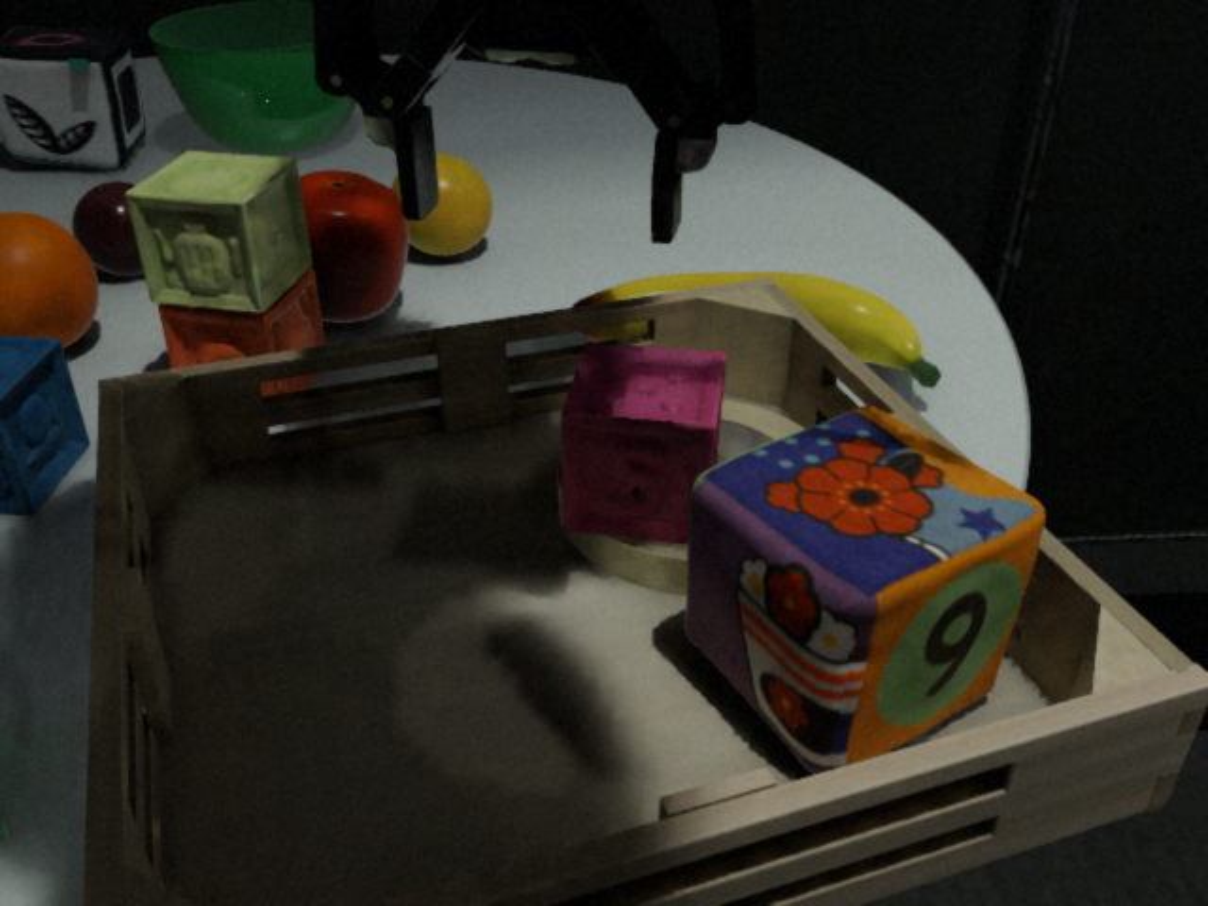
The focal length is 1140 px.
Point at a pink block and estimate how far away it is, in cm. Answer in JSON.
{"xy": [657, 433], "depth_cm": 38.9}
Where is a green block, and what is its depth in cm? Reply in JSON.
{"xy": [204, 227], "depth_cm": 47.7}
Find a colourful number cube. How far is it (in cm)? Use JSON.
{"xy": [793, 535], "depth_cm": 32.3}
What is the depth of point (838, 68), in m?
1.238
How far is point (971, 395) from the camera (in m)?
0.548
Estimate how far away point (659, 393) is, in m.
0.408
